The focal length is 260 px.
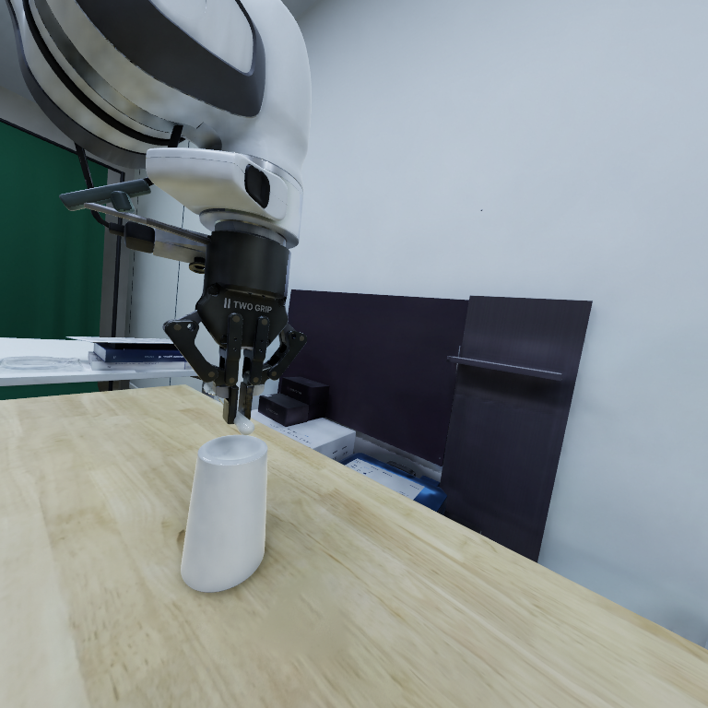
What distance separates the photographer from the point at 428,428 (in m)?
0.959

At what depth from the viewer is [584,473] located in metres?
0.725

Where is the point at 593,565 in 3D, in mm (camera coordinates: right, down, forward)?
(647, 573, 714)

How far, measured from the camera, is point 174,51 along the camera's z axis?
0.496ft

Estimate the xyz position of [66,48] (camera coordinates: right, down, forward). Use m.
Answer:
(-0.168, -0.179, 0.154)

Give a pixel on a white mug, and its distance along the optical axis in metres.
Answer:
[225,550], 0.256 metres

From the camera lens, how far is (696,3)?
2.029 ft

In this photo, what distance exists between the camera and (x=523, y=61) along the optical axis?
81.7 cm

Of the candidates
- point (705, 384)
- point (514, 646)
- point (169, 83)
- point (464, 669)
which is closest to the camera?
point (169, 83)

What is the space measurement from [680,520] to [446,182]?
3.769ft

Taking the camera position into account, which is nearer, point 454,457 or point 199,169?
point 199,169

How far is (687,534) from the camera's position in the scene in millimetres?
620

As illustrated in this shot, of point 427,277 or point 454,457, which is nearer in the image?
point 454,457

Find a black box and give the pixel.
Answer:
[270,407]

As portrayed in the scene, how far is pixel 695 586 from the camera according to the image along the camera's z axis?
61.2cm

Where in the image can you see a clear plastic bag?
[25,360]

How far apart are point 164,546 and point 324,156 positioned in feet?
5.091

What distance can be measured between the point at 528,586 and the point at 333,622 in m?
0.231

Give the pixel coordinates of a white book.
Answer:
[122,366]

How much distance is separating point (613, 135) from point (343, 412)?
1.218m

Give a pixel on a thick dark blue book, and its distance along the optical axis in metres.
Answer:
(144, 356), 0.914 metres

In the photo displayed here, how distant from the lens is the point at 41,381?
28.16 inches
